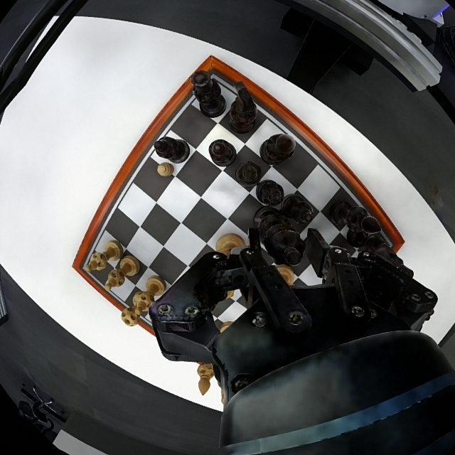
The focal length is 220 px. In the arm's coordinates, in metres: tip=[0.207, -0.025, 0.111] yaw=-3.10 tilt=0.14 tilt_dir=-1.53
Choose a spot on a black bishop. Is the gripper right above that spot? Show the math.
Black bishop: at (357, 215)
Going straight down, the gripper lands at: (277, 233)
Offset right in the picture ≈ 0.083 m
Offset up in the picture ≈ 0.018 m
Picture right, in the arm's axes = (cos(yaw), sin(yaw)) = (cos(-3.10), sin(-3.10)) = (-0.999, -0.042)
Picture up, in the arm's axes = (-sin(yaw), cos(yaw)) = (0.042, -0.999)
Move = offset right * picture right + offset up * picture up = 0.083 * (-0.999, -0.042) + 0.018 * (0.042, -0.999) = (-0.082, -0.021) m
Target = tip + move = (0.207, -0.025) + (-0.082, -0.021) = (0.125, -0.046) m
Distance to move = sqrt((-0.082)^2 + (-0.021)^2) = 0.085 m
Lined up (within 0.02 m)? 0.085 >= 0.02, so no
